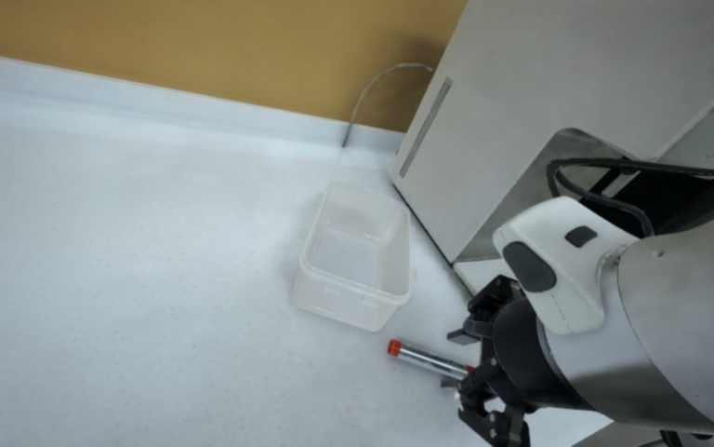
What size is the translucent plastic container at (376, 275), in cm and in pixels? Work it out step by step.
True span ≈ 13.7 cm
Edges: (298, 236), (417, 276)
Span in the image = sqrt((417 - 298)^2 + (276 - 236)^2) = 126 px
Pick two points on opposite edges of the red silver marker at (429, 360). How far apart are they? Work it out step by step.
True span ≈ 9.2 cm
Edges: (387, 345), (467, 374)
Span in the image = sqrt((467 - 387)^2 + (374 - 345)^2) = 85 px
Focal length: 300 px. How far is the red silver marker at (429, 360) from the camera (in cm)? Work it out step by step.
Distance = focal length * true span / span in the image = 300 * 9.2 / 85 = 32.5 cm
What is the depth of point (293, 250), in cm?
40.1
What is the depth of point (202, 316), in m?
0.298
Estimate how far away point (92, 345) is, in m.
0.250
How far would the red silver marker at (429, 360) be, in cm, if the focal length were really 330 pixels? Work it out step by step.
Distance = focal length * true span / span in the image = 330 * 9.2 / 85 = 35.7 cm
